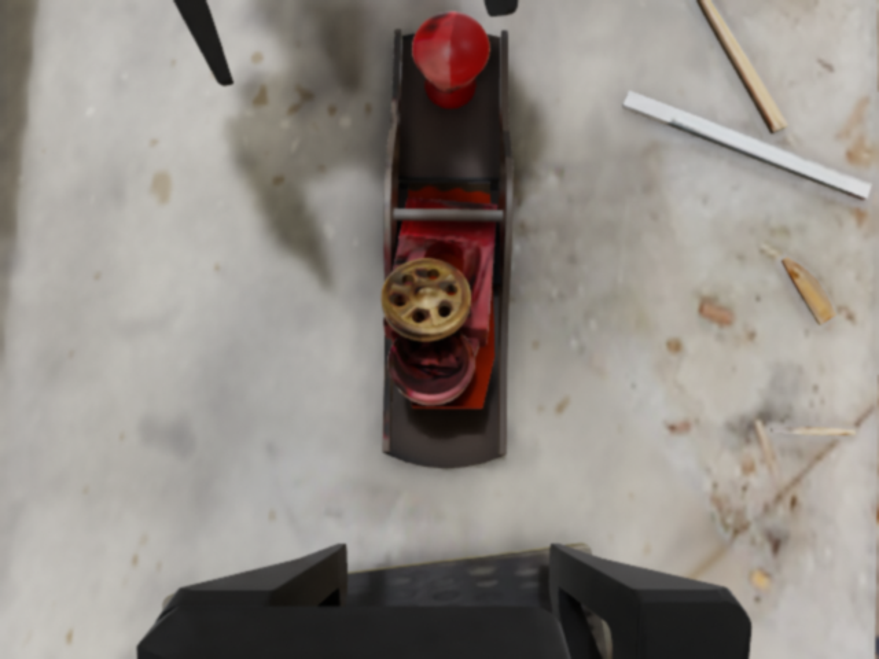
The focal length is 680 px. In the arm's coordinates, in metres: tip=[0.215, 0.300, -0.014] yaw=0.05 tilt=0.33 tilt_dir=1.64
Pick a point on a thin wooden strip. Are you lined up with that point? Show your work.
Thin wooden strip: pixel (751, 85)
Going straight down, the gripper lands at: (447, 530)
Offset right in the image ≈ 0.131 m
Offset up in the image ≈ 0.187 m
Image right, in the arm's axes = (cos(yaw), sin(yaw)) = (cos(0.05), sin(0.05)) = (0.999, 0.050)
Image up, in the arm's axes = (-sin(yaw), cos(yaw)) = (-0.050, 0.999)
Move = offset right * image right + offset up * image up = 0.131 * (0.999, 0.050) + 0.187 * (-0.050, 0.999) = (0.122, 0.193) m
Target = tip + move = (0.215, 0.300) + (0.122, 0.193) = (0.337, 0.493) m
Length of the move = sqrt(0.122^2 + 0.193^2) = 0.228 m
Lined up (within 0.02 m)? 0.228 >= 0.02, so no
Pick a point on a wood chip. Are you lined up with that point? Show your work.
Wood chip: pixel (812, 301)
Going straight down, the gripper lands at: (447, 530)
Offset right in the image ≈ 0.151 m
Offset up in the image ≈ 0.092 m
Image right, in the arm's axes = (cos(yaw), sin(yaw)) = (cos(0.05), sin(0.05)) = (0.999, 0.050)
Image up, in the arm's axes = (-sin(yaw), cos(yaw)) = (-0.050, 0.999)
Move = offset right * image right + offset up * image up = 0.151 * (0.999, 0.050) + 0.092 * (-0.050, 0.999) = (0.146, 0.099) m
Target = tip + move = (0.215, 0.300) + (0.146, 0.099) = (0.361, 0.399) m
Length of the move = sqrt(0.146^2 + 0.099^2) = 0.176 m
Lined up (within 0.02 m)? 0.176 >= 0.02, so no
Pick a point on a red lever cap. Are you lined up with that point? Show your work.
Red lever cap: pixel (447, 327)
Going straight down, the gripper lands at: (447, 530)
Offset right in the image ≈ 0.000 m
Offset up in the image ≈ 0.071 m
Image right, in the arm's axes = (cos(yaw), sin(yaw)) = (cos(0.05), sin(0.05)) = (0.999, 0.050)
Image up, in the arm's axes = (-sin(yaw), cos(yaw)) = (-0.050, 0.999)
Move = offset right * image right + offset up * image up = 0.000 * (0.999, 0.050) + 0.071 * (-0.050, 0.999) = (-0.004, 0.071) m
Target = tip + move = (0.215, 0.300) + (-0.004, 0.071) = (0.211, 0.371) m
Length of the move = sqrt((-0.004)^2 + 0.071^2) = 0.071 m
Lined up (within 0.02 m)? 0.071 >= 0.02, so no
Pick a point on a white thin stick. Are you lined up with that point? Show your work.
White thin stick: pixel (734, 137)
Going straight down, the gripper lands at: (447, 530)
Offset right in the image ≈ 0.122 m
Offset up in the image ≈ 0.162 m
Image right, in the arm's axes = (cos(yaw), sin(yaw)) = (cos(0.05), sin(0.05)) = (0.999, 0.050)
Image up, in the arm's axes = (-sin(yaw), cos(yaw)) = (-0.050, 0.999)
Move = offset right * image right + offset up * image up = 0.122 * (0.999, 0.050) + 0.162 * (-0.050, 0.999) = (0.114, 0.168) m
Target = tip + move = (0.215, 0.300) + (0.114, 0.168) = (0.329, 0.468) m
Length of the move = sqrt(0.114^2 + 0.168^2) = 0.203 m
Lined up (within 0.02 m)? 0.203 >= 0.02, so no
